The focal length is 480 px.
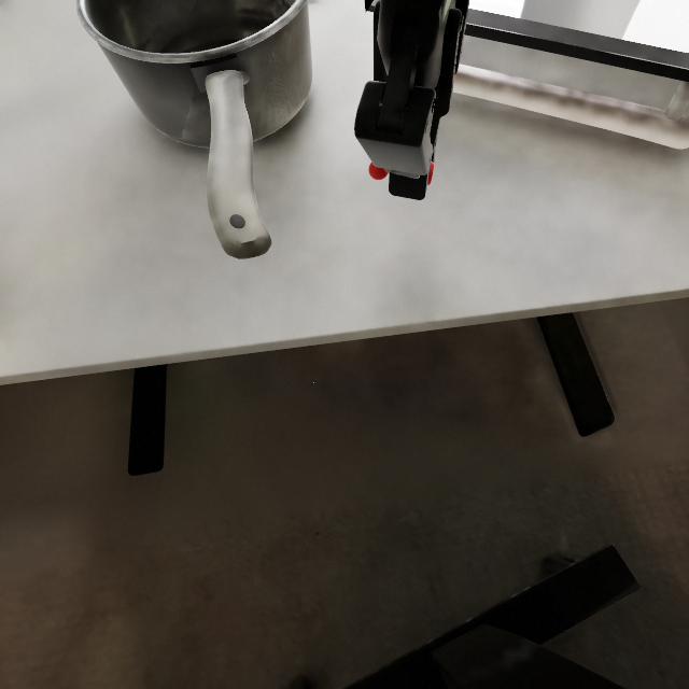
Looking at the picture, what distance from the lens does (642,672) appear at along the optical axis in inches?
32.67

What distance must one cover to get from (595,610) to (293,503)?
55.3 cm

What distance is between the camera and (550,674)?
16.88 inches

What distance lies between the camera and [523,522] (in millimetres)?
936

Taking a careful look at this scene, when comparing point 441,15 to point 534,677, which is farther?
point 534,677

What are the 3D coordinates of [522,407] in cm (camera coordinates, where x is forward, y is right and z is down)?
(102.8, 37.8, 13.4)

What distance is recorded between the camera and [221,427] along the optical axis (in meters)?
1.042

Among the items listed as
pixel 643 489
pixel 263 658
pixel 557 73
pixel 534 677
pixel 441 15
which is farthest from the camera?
pixel 643 489

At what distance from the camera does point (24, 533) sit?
0.973 metres

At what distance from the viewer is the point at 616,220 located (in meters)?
0.318

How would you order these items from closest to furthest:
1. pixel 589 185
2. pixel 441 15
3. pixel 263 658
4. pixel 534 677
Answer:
pixel 441 15
pixel 589 185
pixel 534 677
pixel 263 658

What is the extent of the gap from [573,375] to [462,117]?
0.803m

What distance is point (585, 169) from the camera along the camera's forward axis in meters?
0.336

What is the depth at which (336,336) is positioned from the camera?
0.975ft

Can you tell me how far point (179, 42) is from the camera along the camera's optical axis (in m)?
0.397

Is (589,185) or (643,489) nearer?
(589,185)

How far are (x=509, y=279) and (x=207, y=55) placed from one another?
0.731 feet

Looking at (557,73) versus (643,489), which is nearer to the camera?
(557,73)

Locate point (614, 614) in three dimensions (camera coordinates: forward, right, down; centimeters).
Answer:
(86.7, 48.3, 48.3)

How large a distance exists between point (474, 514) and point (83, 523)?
0.781 m

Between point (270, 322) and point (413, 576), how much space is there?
77.5 centimetres

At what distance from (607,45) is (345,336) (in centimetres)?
25.1

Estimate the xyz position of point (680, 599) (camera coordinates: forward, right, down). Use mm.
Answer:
(871, 606, 458)
